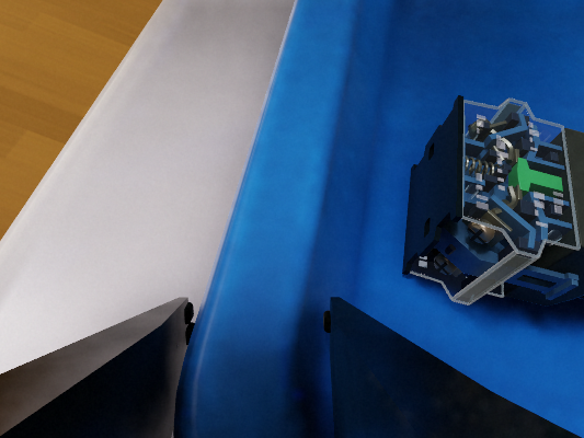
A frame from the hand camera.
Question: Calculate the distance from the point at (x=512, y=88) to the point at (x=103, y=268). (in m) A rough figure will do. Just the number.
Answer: 0.13

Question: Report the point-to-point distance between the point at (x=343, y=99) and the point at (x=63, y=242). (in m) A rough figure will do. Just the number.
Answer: 0.06

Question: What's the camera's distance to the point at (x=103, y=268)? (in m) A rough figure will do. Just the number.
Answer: 0.10

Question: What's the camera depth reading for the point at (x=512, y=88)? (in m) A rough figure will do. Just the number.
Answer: 0.15

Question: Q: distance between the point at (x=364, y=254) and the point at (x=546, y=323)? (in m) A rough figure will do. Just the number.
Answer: 0.05

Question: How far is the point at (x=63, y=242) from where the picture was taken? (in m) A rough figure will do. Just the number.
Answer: 0.10

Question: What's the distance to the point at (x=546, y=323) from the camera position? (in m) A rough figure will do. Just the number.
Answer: 0.11

